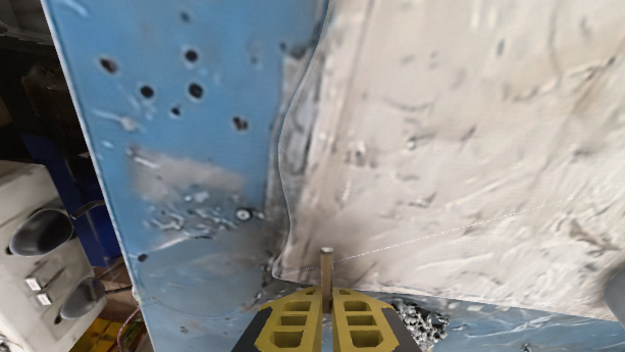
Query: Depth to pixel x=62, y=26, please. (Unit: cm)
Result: 8.1 centimeters.
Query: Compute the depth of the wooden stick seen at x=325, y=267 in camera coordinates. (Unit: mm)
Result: 109 millimeters.
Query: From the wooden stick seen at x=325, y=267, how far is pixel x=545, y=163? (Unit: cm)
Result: 9.4 centimeters.
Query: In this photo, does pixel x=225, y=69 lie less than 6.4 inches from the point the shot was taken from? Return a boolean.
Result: True
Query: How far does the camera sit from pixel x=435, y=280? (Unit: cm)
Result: 11.7 centimeters.
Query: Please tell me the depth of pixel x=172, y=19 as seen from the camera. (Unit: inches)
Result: 3.1 inches.
